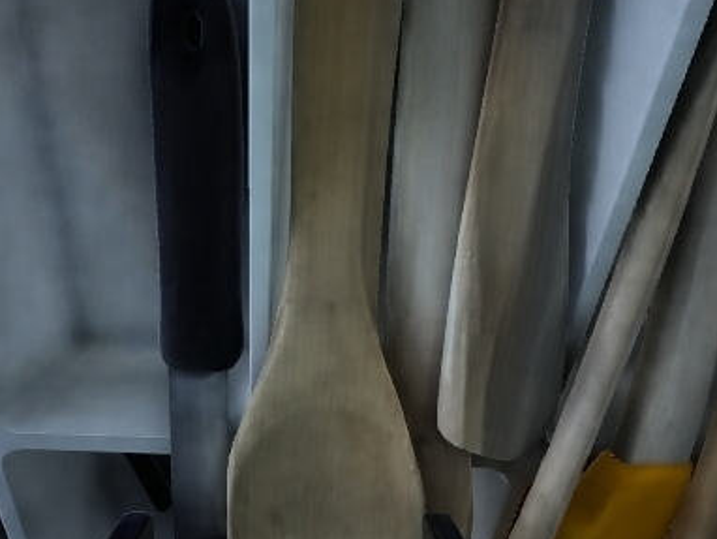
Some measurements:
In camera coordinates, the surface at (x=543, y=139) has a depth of 0.095 metres.
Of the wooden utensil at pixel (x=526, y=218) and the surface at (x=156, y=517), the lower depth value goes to the wooden utensil at pixel (x=526, y=218).
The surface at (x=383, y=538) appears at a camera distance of 0.119 metres.
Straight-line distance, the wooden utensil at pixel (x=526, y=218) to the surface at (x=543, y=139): 0.020 metres.
